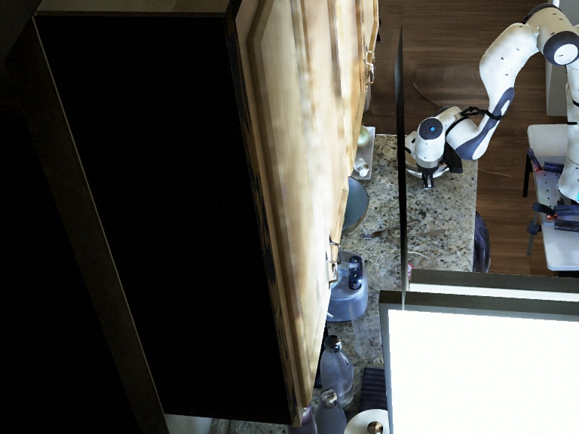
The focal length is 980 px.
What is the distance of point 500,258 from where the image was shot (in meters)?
4.270

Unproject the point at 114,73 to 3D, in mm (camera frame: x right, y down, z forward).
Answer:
(-271, -222, 1517)

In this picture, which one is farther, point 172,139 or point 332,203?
point 332,203

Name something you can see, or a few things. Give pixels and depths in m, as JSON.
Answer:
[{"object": "clear bottle", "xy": [338, 367], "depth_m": 2.566}]

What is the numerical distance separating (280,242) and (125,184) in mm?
297

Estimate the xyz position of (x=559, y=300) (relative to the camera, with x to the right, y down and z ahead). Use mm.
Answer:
(455, 141, 1657)

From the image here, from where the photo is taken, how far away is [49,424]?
3.883 meters

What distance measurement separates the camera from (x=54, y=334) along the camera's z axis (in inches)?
165.83

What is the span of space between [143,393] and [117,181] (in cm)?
56.6

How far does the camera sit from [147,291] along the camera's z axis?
189.3 cm

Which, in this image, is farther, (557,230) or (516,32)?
(557,230)

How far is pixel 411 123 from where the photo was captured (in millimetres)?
4972

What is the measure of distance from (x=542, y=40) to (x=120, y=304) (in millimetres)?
1490

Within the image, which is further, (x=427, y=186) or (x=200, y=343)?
(x=427, y=186)

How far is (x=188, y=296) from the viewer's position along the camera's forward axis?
1881 millimetres

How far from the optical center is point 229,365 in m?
2.021

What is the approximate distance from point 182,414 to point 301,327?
410mm

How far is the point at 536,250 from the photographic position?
4281 millimetres
